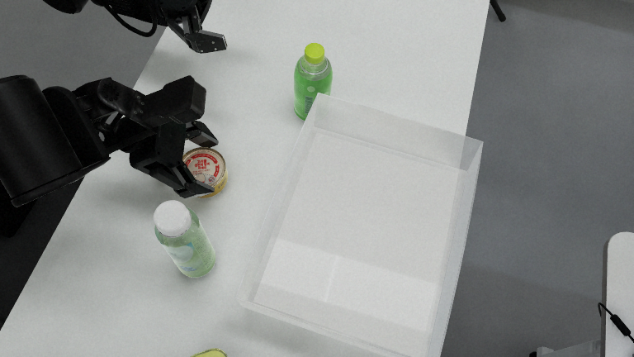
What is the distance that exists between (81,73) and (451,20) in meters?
1.422

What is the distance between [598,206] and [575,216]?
0.300ft

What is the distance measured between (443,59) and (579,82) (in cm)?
123.8

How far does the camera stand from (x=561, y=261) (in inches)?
62.57

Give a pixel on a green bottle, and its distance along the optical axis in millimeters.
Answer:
(191, 261), 663 millimeters

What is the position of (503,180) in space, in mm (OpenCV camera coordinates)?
(632, 7, 1707)

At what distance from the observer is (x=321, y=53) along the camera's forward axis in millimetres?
732

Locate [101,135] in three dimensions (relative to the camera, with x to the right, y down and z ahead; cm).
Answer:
(-74.3, -14.9, 173.3)

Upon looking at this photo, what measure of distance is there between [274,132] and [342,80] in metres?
0.161

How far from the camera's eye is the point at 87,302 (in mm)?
715

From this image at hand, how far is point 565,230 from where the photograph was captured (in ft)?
5.368

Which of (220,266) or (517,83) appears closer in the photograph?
(220,266)

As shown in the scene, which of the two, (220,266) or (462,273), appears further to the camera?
(462,273)

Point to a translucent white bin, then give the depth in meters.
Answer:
(356, 259), 0.755 meters

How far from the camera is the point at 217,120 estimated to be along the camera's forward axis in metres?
0.854

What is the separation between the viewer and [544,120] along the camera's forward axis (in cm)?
181.9

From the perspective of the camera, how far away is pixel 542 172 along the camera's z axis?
172.6 cm

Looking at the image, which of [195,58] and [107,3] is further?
[195,58]

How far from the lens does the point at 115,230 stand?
0.763 meters
